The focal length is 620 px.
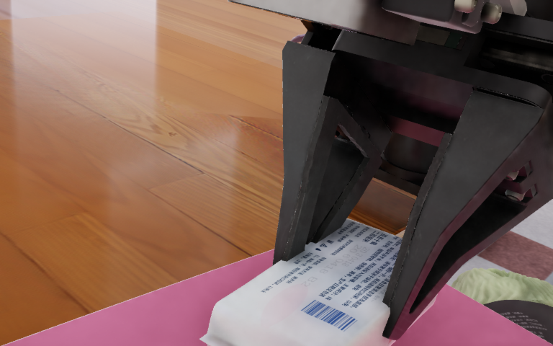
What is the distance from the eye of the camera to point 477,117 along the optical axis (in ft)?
0.582

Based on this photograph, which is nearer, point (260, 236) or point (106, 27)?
point (260, 236)

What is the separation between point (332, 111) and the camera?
208 mm

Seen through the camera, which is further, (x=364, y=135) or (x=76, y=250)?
(x=76, y=250)

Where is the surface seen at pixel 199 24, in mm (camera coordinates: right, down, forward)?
(-154, -294, 1238)

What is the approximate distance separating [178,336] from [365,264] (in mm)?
74

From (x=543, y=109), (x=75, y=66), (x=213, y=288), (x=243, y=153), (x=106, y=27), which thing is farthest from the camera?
(x=106, y=27)

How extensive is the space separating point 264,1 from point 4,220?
1.391ft

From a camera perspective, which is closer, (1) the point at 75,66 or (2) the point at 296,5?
(2) the point at 296,5

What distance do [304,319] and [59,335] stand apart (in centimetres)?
9.5

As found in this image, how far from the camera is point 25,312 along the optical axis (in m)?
0.408

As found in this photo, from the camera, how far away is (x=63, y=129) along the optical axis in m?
0.689

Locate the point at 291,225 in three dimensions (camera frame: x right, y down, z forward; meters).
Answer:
(0.005, 0.018, 0.212)

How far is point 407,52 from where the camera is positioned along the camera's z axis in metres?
0.193

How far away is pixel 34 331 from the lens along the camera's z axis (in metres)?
0.393

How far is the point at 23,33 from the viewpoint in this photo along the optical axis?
1030 millimetres

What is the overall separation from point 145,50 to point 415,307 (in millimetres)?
896

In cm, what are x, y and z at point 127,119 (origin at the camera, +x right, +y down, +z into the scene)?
(-17.6, -6.3, 73.7)

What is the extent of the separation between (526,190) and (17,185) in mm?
478

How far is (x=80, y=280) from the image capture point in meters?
0.446

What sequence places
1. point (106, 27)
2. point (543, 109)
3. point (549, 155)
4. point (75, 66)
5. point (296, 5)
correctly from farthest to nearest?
point (106, 27) → point (75, 66) → point (549, 155) → point (543, 109) → point (296, 5)

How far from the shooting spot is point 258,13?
1.415 m

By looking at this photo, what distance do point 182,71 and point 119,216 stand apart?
1.465 ft
